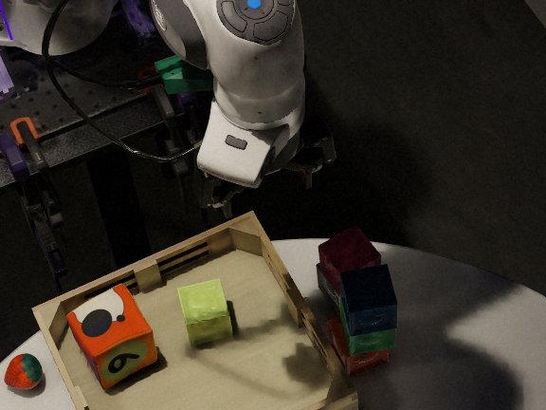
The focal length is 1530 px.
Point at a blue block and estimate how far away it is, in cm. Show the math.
Location: (368, 290)
Edge pixels: (363, 268), (375, 332)
Size in the image = sqrt((375 - 363)**2 + (332 - 268)**2) = 65 px
Physical size ~ 7.4 cm
Distance = focal length * physical size / size in the image = 1530 * 7.4 / 65 = 174.2 cm
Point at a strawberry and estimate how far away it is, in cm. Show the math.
Location: (26, 375)
Edge pixels: (19, 388), (30, 354)
Size in the image = sqrt((30 - 19)**2 + (388 - 354)**2) = 36 px
Physical size ~ 4.4 cm
Distance = focal length * physical size / size in the image = 1530 * 4.4 / 36 = 187.0 cm
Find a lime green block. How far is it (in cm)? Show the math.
Location: (204, 307)
Edge pixels: (198, 282), (212, 340)
Size in the image = sqrt((212 - 198)**2 + (340 - 282)**2) = 60 px
Physical size ~ 7.3 cm
Distance = focal length * physical size / size in the image = 1530 * 7.3 / 60 = 186.2 cm
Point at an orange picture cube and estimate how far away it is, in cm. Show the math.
Location: (131, 344)
Edge pixels: (93, 298), (134, 371)
Size in the image = sqrt((134 - 93)**2 + (371 - 298)**2) = 84 px
Physical size ~ 10.3 cm
Distance = focal length * physical size / size in the image = 1530 * 10.3 / 84 = 187.6 cm
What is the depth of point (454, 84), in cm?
295.2
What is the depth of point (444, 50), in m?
3.001
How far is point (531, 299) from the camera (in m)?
1.845
